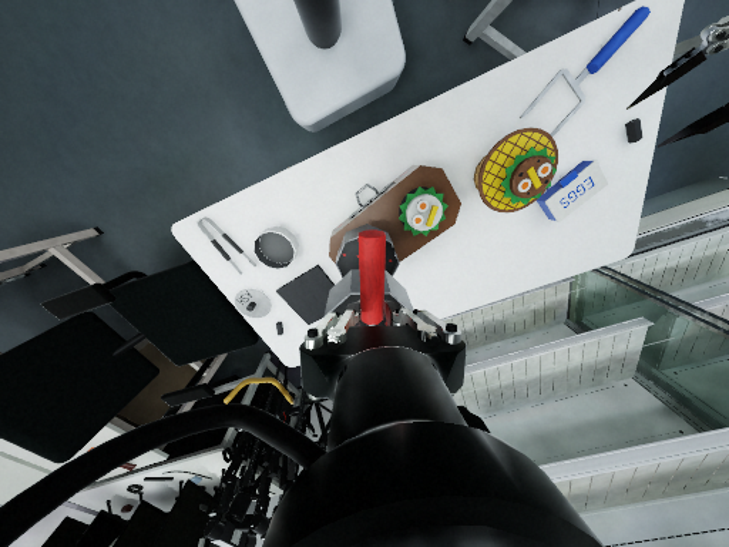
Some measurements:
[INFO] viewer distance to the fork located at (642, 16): 390 millimeters
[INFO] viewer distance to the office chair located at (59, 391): 811 millimeters
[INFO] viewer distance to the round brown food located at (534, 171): 406 millimeters
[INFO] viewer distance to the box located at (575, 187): 514 millimeters
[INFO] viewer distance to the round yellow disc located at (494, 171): 440 millimeters
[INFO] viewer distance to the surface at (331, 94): 807 millimeters
